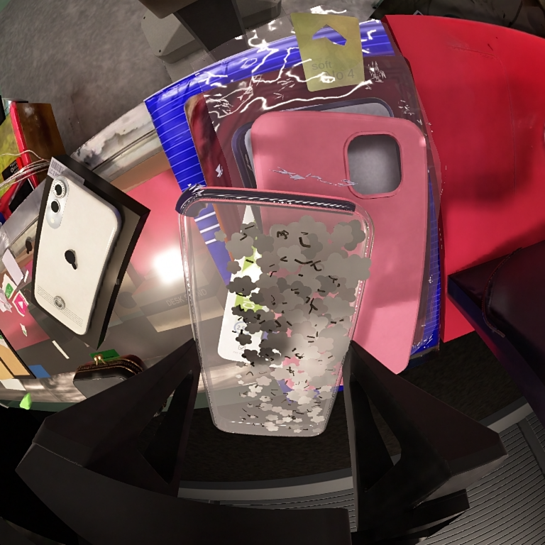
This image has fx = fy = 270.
depth at the white smartphone located at (80, 214) (cm) = 15.9
d(the clear floral phone case located at (306, 284), the point at (417, 137)) (cm) = 8.0
true distance the white smartphone located at (80, 214) to the tan board located at (17, 365) (cm) = 40.6
closer one (the clear floral phone case located at (306, 284), the tan board located at (17, 365)) = clear floral phone case
